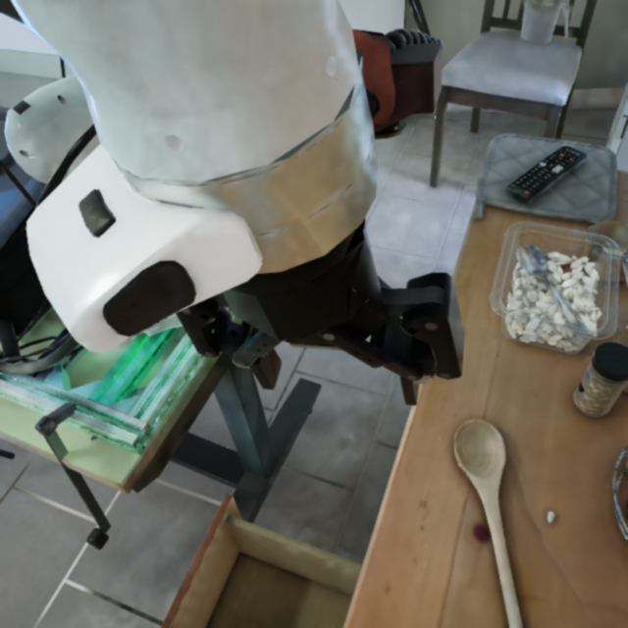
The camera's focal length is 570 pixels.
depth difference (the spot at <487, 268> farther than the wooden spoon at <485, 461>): 7.9in
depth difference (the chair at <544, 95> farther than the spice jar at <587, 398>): 48.7in
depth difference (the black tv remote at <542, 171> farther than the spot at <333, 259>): 27.5in
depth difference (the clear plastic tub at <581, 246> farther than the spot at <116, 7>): 25.8in
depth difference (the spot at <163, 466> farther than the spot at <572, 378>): 7.8in
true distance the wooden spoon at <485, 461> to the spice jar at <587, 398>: 5.6in
